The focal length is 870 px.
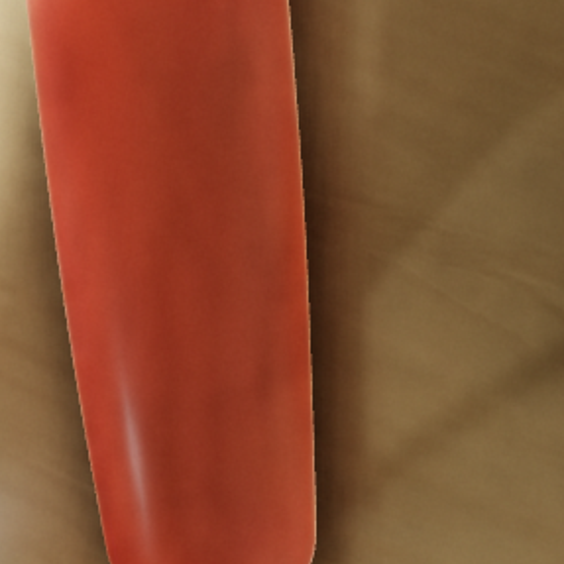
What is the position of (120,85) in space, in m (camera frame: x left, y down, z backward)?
(0.025, -0.030, -0.142)

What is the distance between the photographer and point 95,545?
0.16 metres

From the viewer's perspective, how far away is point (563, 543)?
0.16 meters

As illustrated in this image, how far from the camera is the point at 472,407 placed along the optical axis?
0.520 ft

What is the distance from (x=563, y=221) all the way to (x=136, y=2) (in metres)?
0.08

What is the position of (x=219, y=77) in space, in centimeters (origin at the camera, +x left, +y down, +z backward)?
(1.0, -3.1, -14.2)

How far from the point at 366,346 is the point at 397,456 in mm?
21

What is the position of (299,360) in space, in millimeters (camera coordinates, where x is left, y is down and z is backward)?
(-3, 13, -144)

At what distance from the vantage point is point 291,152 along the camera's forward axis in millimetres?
146

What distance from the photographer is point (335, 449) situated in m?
0.16

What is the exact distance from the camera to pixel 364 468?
158 millimetres

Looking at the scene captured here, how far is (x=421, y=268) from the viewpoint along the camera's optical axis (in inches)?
6.31

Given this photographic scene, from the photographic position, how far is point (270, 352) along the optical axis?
14.2 centimetres

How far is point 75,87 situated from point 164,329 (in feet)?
0.13

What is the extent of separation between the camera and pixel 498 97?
0.533 feet
